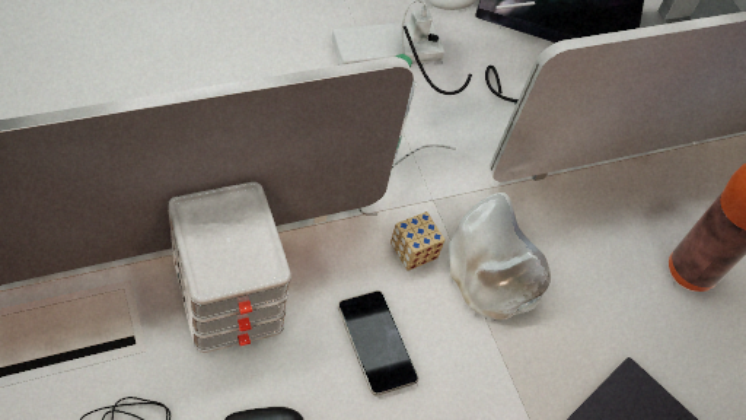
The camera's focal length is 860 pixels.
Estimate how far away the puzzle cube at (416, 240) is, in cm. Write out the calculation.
True size: about 8.0 cm
Endpoints: (396, 253), (438, 227)
Apparent size = sqrt((438 - 396)^2 + (253 - 227)^2) = 49 px
Distance from the camera = focal length * true size / apparent size = 860 * 8.0 / 49 = 140.4 cm
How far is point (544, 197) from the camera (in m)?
1.471
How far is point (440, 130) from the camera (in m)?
1.521
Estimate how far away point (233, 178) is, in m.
1.197
